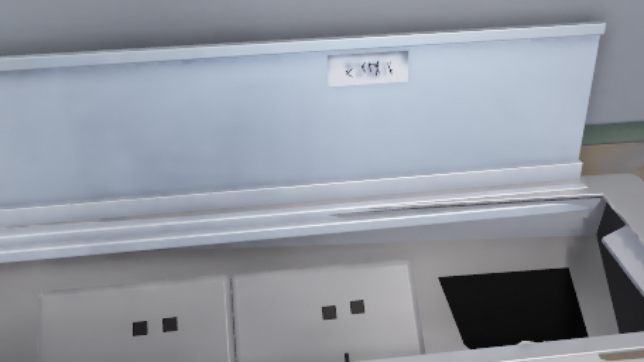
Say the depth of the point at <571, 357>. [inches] 8.1 in
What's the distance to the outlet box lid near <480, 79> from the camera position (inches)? 10.6 in
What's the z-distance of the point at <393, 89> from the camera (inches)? 10.5 in
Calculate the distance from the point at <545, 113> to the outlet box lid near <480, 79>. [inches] 1.5 in
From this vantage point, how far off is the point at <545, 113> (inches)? 11.1 in
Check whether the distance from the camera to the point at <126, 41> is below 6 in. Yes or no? No
